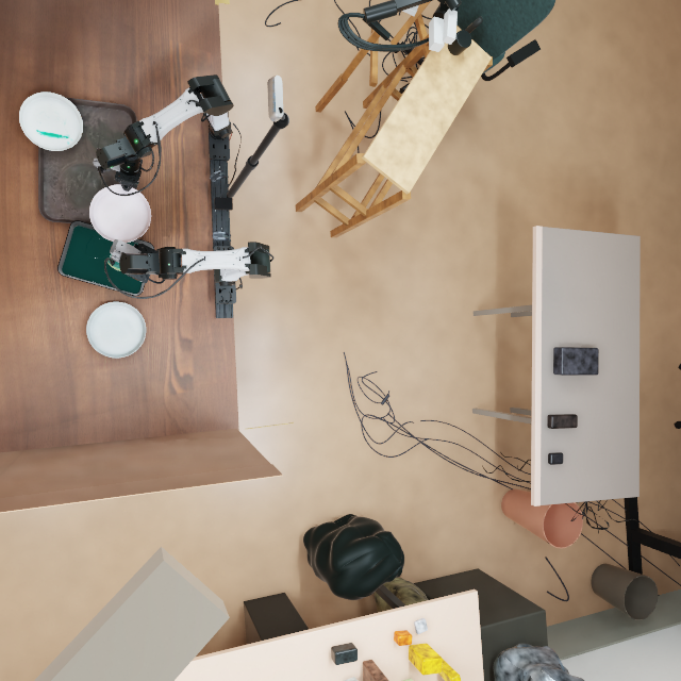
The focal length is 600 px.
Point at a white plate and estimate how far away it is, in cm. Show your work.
Location: (110, 341)
Endpoints: (86, 329), (145, 329)
Size in pixels = 145 - 86 = 59 px
Real size ≈ 18.5 cm
Depth = focal length × real size / size in pixels = 600 × 18.5 / 59 = 188.1 cm
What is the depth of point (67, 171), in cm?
193.8
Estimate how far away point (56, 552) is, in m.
2.612
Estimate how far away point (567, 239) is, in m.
2.617
